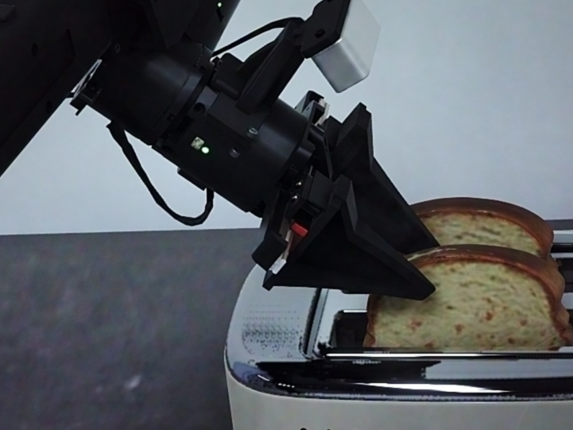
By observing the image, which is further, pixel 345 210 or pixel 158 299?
pixel 158 299

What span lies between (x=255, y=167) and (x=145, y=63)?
7.4 centimetres

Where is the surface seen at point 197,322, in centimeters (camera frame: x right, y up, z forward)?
(-5.9, -7.1, 163.4)

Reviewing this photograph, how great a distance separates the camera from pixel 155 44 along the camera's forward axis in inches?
46.12

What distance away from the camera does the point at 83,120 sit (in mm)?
1717

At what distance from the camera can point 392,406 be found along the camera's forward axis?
121.9cm

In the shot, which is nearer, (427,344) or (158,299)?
(427,344)

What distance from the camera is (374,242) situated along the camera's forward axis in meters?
1.21

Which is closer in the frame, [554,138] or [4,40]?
[4,40]

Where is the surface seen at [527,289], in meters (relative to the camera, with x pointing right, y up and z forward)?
(0.121, -0.038, 1.240)

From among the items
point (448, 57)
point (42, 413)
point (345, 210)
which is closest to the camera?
point (345, 210)

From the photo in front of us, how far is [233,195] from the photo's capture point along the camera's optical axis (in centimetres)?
121.8

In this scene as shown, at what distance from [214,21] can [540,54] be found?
0.47 meters

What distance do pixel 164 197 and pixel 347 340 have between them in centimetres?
47.5

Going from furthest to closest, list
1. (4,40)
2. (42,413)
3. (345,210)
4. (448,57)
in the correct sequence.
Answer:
(448,57), (42,413), (345,210), (4,40)

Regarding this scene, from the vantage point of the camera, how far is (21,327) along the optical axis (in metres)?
1.65

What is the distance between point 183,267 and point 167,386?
15.1 centimetres

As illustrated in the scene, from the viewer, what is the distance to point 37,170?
5.713ft

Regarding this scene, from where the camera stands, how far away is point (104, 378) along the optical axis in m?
1.58

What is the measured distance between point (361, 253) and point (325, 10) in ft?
0.40

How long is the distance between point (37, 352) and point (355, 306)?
0.40 meters

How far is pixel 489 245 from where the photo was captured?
4.105 feet

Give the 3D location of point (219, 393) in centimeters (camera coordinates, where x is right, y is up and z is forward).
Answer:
(-4.2, -11.3, 155.5)
